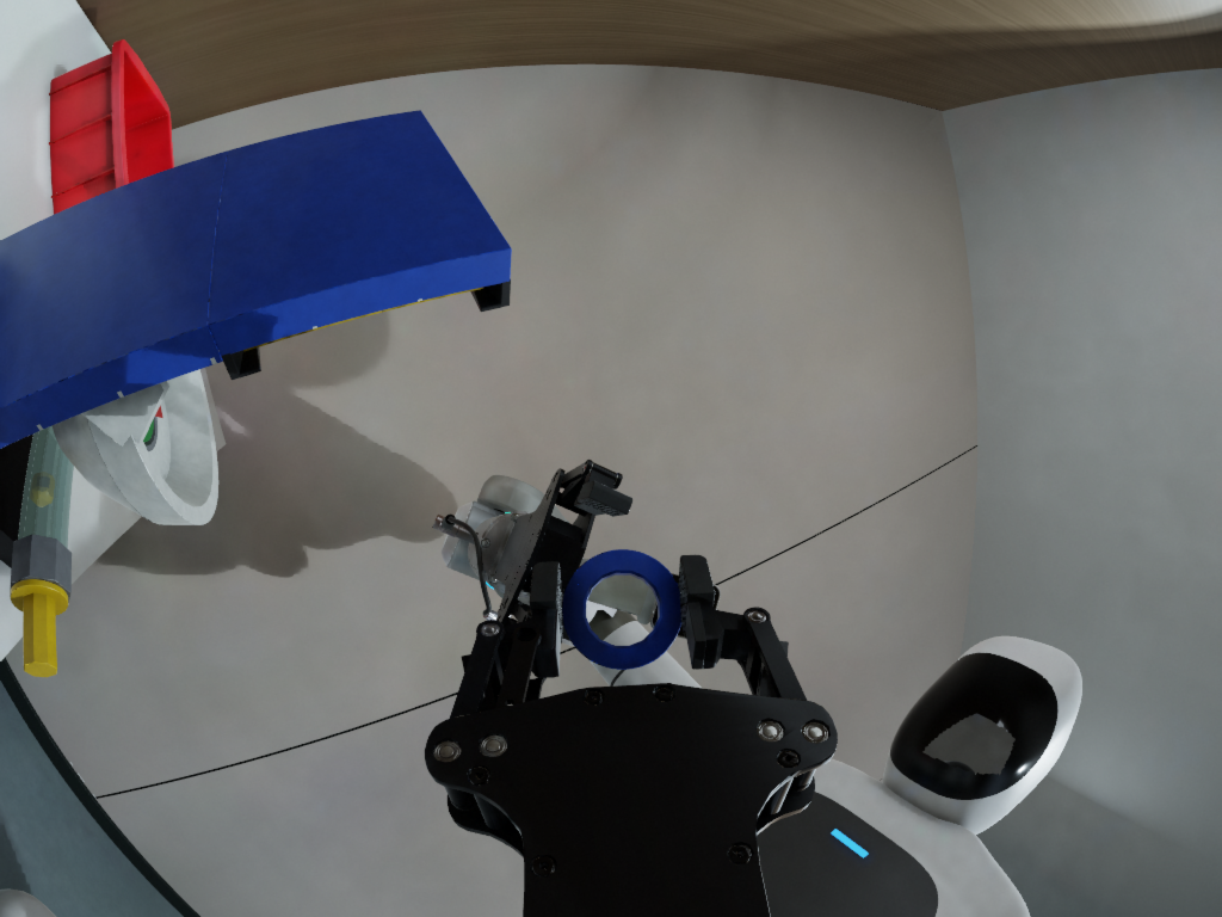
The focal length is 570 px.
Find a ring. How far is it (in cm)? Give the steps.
Position in the image: (578, 585)
Endpoints: (621, 549), (621, 669)
Size in the image = 669 - 549 = 120 px
Physical size: about 3.8 cm
Depth = focal length * physical size / size in the image = 570 * 3.8 / 120 = 18.1 cm
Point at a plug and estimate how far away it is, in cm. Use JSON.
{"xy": [31, 596], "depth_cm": 13.9}
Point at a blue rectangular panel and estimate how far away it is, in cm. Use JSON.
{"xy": [217, 250], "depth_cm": 16.1}
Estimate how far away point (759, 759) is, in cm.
10.6
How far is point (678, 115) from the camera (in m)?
0.95
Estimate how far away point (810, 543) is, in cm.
130.2
